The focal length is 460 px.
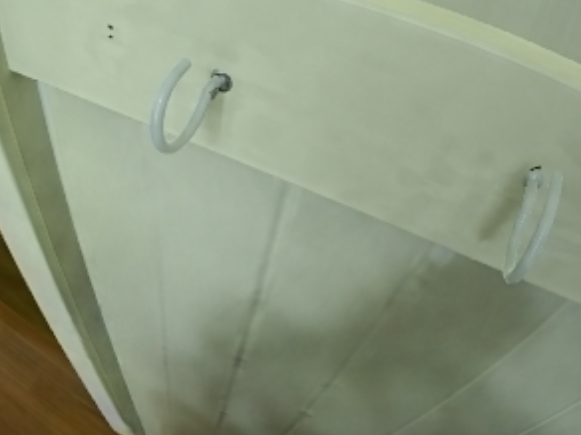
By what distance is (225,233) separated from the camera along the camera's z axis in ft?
0.928

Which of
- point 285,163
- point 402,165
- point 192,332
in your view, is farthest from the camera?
point 192,332

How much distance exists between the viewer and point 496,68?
5.23 inches

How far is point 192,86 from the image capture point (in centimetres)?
18.5

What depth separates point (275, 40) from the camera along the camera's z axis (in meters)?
0.155

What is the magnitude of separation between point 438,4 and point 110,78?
0.498 feet

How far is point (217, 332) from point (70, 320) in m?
0.210

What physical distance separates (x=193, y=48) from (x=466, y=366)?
10.09 inches

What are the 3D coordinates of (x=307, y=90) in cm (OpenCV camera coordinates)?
(0.7, -4.7, 16.6)

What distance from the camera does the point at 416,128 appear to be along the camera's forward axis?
160 mm

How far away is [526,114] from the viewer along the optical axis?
0.139 m

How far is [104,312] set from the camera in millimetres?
496

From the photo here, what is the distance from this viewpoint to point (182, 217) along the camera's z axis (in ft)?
0.952

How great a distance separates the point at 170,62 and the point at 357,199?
0.099m

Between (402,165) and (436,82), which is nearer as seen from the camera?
(436,82)

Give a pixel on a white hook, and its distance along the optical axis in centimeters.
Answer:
[162,102], 13.8 centimeters

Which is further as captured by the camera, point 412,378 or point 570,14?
point 412,378

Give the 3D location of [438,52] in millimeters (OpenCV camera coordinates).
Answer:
(50, -50, 137)
